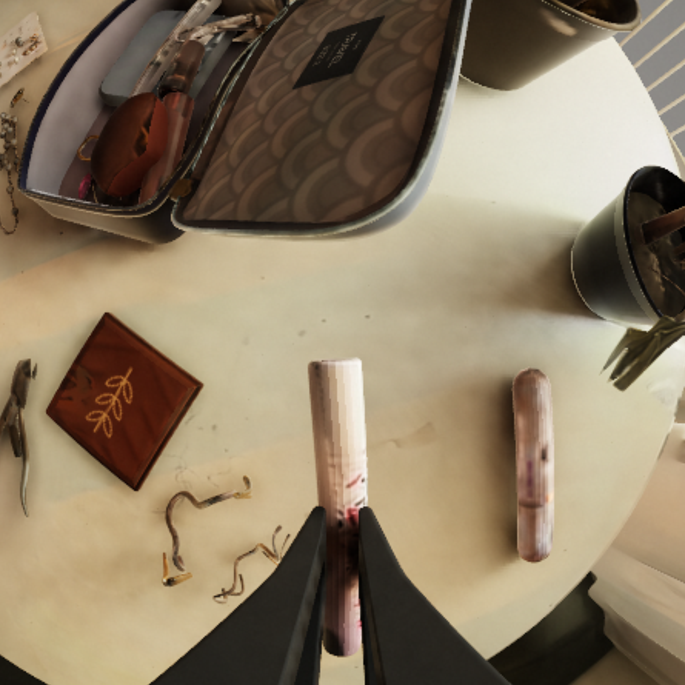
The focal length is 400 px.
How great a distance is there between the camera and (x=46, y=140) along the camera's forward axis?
176 millimetres

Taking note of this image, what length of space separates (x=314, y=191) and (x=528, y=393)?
6.46 inches

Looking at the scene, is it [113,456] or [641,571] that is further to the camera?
[641,571]

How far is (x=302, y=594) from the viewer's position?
61 mm

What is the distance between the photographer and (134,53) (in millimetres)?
198

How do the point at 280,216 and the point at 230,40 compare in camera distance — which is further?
the point at 230,40

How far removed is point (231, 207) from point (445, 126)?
0.080 m

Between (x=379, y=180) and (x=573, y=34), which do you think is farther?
(x=573, y=34)

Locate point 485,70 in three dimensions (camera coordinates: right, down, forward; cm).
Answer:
(9.7, -18.6, 21.7)

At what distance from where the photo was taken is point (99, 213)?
16.6 cm

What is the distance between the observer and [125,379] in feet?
0.647

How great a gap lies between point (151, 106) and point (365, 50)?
0.402 feet

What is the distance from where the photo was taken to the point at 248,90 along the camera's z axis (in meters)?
0.168

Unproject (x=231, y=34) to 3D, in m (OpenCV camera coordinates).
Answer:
(-0.078, -0.210, 0.210)

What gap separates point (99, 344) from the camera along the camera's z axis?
0.643 ft

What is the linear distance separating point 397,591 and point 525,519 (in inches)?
7.26

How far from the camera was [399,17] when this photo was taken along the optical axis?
0.417ft
